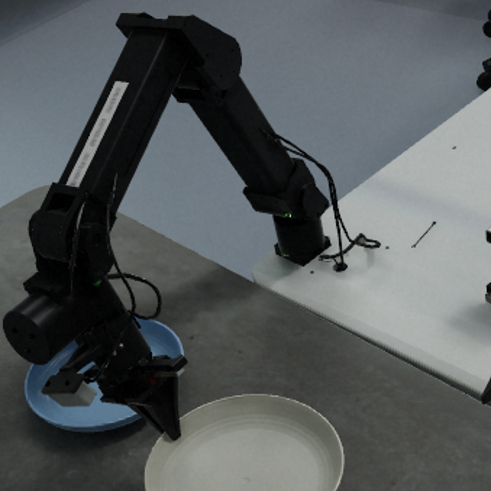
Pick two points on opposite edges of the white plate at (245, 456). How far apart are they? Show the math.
Real size ≈ 19.6 cm
Edges: (145, 471), (342, 471)
Apparent size = 342 − 145 = 197 px
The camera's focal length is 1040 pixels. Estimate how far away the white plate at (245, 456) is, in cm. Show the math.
Depth = focal length × real size ÷ apparent size = 1040 × 19.6 ÷ 197 = 103.5 cm
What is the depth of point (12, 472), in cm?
118.1
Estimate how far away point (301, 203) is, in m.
1.285
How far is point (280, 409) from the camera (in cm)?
108.8
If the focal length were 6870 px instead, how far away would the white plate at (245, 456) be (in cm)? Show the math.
Depth = focal length × real size ÷ apparent size = 6870 × 19.6 ÷ 197 = 683.5 cm
